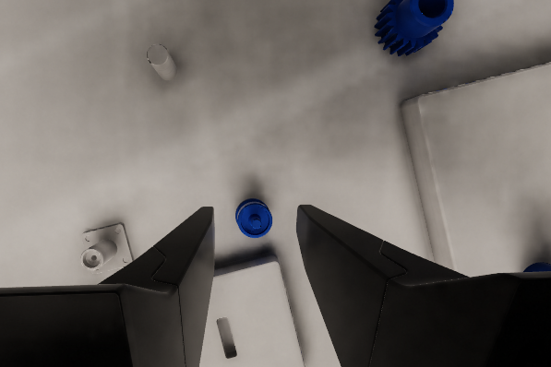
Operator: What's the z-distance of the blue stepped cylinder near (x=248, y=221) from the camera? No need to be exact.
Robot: Approximately 5 in.
